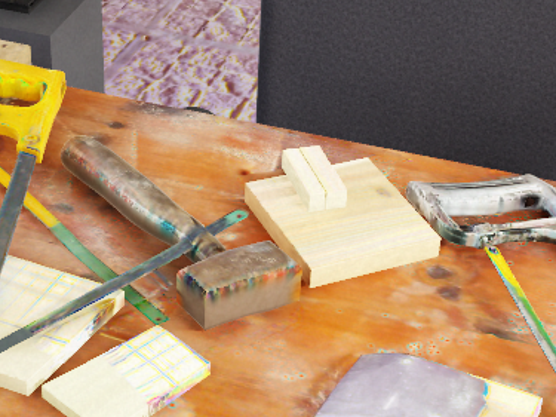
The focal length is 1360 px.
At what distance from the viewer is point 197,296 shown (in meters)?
1.032

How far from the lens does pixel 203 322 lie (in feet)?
3.403

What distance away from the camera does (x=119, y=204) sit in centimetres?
114.3

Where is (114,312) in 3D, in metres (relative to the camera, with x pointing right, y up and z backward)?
(-0.126, -0.080, -1.055)

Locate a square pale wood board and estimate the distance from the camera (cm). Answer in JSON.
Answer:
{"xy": [384, 215], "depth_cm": 115.6}

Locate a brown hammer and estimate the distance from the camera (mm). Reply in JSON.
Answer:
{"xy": [215, 291], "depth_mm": 1027}

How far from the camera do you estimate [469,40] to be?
1676mm

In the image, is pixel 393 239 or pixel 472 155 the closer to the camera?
pixel 393 239

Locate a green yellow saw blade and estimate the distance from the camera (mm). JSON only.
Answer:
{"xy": [106, 276], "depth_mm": 1098}

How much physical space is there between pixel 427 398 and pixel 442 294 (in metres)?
0.151

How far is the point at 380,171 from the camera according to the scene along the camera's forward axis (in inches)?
49.26

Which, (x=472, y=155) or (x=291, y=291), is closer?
(x=291, y=291)

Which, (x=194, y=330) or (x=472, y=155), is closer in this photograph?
(x=194, y=330)

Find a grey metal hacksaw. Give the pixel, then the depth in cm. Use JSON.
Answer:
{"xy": [531, 190], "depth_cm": 119.1}

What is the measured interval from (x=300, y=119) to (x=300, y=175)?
64.3 cm

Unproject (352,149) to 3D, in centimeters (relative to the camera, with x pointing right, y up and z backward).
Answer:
(7.0, 5.6, -128.1)

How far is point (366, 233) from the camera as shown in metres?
1.133

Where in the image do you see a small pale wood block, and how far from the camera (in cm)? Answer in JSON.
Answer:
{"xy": [329, 186], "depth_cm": 115.7}

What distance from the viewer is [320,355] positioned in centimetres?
103.0

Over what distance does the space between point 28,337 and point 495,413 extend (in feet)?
1.131

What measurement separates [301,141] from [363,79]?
0.478 metres

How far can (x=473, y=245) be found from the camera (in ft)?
3.751
